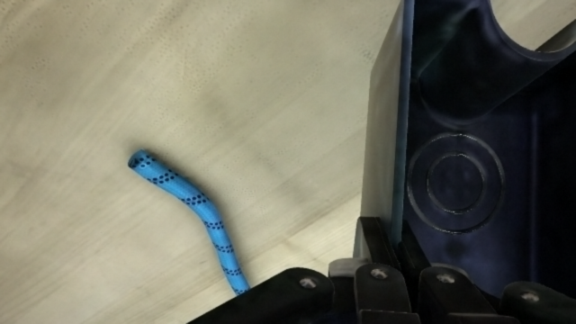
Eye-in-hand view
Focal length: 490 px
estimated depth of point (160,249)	38 centimetres
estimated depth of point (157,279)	40 centimetres
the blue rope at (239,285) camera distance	38 centimetres
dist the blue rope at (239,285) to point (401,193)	26 centimetres
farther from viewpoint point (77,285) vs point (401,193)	Point (77,285)
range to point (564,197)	20 centimetres
